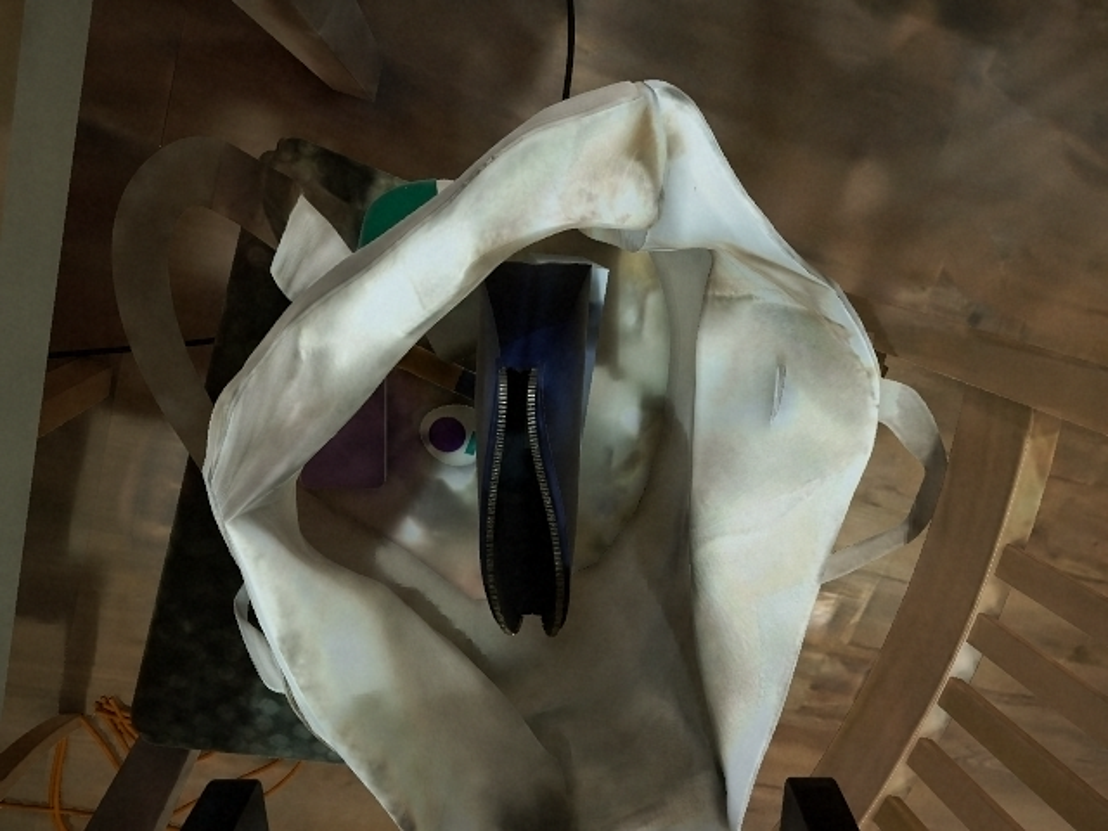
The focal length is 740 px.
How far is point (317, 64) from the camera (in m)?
0.64
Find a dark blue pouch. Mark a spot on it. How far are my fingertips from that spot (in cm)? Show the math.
Where the fingertips would meet: at (525, 780), depth ≈ 12.3 cm
Dark blue pouch: at (513, 343), depth ≈ 31.2 cm
Ahead = object depth - fingertip depth = 31.2 - 12.3 = 18.9 cm
Right of the fingertips ≈ -1.2 cm
Down from the fingertips ≈ -9.1 cm
Distance = sqrt(ahead^2 + right^2 + down^2) = sqrt(18.9^2 + (-1.2)^2 + (-9.1)^2) = 21.0 cm
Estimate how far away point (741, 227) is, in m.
0.25
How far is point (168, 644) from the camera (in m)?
0.49
